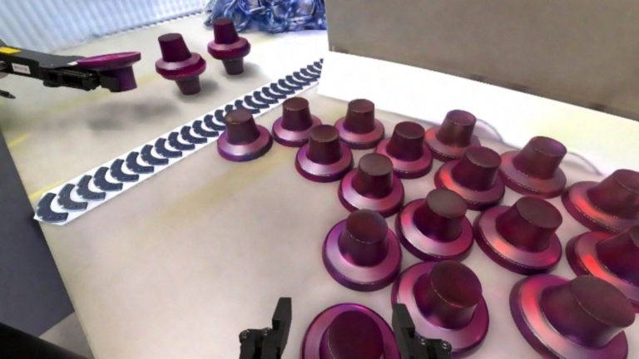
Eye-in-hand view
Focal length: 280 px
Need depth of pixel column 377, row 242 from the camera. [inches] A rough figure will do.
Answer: The depth is 9 inches.
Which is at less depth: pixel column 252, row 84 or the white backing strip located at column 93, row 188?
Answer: The white backing strip located at column 93, row 188, by the look of it.
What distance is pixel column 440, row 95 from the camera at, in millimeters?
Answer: Pixel column 440, row 95 sits about 402 millimeters away.
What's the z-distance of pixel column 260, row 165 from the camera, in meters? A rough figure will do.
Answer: I'd say 0.37 meters.
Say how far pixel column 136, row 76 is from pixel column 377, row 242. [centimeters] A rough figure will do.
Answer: It's about 58 centimeters.
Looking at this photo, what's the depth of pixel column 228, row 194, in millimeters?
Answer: It's roughly 333 millimeters from the lens.
